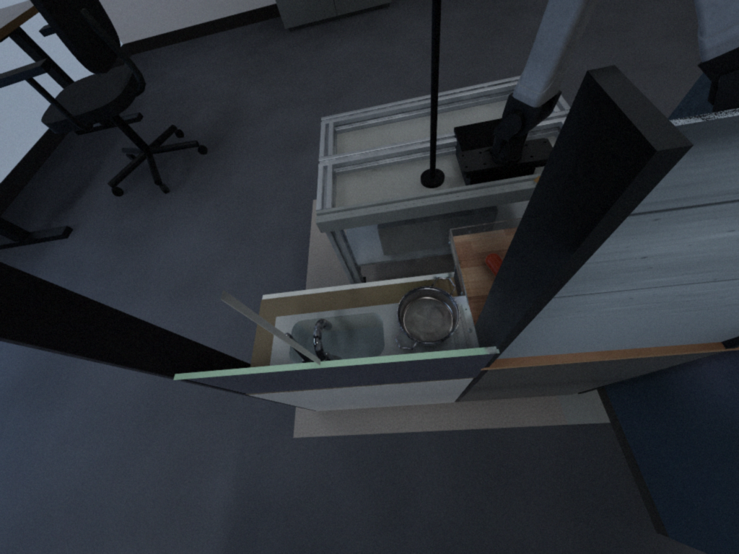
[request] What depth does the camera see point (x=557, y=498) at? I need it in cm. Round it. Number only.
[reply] 73
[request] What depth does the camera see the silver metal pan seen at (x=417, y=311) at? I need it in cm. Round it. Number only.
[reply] 48
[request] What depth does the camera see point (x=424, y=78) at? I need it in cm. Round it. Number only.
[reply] 181
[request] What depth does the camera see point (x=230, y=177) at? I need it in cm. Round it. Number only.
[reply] 165
